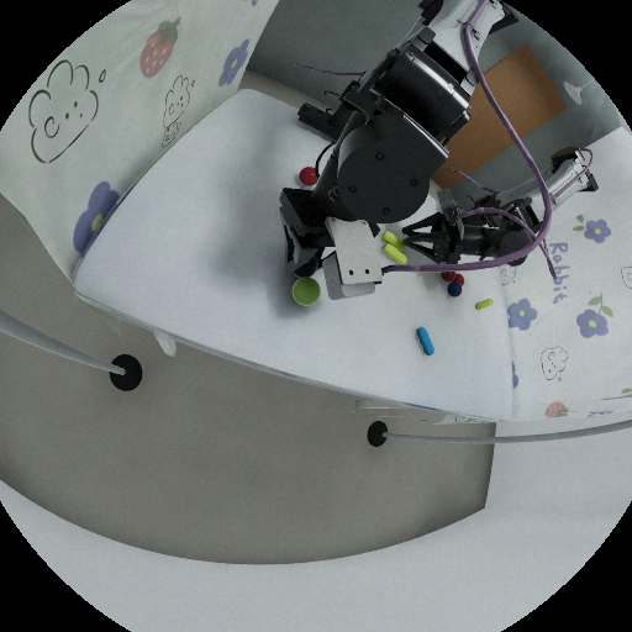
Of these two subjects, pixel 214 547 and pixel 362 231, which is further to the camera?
pixel 214 547

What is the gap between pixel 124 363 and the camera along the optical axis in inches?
29.06

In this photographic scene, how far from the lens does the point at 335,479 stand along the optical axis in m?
1.011

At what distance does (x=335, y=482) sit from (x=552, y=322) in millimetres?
1096

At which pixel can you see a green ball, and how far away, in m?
[303, 286], 0.296 m

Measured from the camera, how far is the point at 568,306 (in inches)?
19.20

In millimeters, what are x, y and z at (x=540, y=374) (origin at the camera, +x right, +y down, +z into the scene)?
(668, 175, 528)

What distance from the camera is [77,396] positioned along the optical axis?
0.609 metres

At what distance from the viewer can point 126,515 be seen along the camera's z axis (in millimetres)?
551

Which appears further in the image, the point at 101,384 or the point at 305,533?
the point at 305,533

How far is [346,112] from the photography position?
1.323 ft

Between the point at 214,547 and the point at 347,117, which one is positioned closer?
the point at 347,117

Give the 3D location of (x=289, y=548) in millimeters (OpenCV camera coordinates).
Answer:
(-120, 1055, 796)

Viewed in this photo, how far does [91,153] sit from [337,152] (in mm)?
259

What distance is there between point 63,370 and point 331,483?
124.7 cm

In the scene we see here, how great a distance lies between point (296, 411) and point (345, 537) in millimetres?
753

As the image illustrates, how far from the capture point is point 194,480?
29.27 inches

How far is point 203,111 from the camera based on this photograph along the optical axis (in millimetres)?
369
